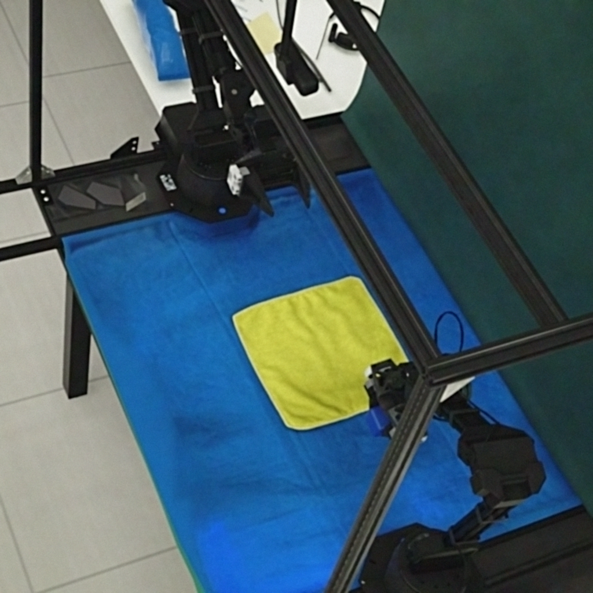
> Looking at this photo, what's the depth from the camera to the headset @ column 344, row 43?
Around 9.6 feet
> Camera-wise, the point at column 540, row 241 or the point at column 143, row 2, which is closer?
The point at column 540, row 241
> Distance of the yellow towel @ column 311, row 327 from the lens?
Around 7.8 feet
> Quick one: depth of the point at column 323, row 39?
Around 9.6 feet
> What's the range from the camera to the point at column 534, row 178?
Around 7.1 feet
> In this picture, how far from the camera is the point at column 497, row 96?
Around 7.3 feet
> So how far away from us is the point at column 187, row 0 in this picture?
Around 7.6 feet
